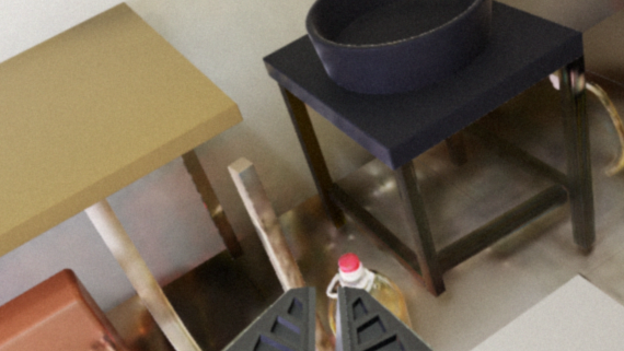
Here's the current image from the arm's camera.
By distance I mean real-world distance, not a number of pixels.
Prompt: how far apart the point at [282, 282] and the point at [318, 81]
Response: about 0.42 m

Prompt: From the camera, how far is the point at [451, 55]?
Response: about 1.30 m

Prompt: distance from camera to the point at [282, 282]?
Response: about 1.34 m

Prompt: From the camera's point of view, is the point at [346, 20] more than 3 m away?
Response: no

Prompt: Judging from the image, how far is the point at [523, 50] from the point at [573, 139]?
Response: about 0.26 m

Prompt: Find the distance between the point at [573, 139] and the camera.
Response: about 1.48 m

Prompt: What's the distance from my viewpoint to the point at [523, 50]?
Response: about 1.33 m

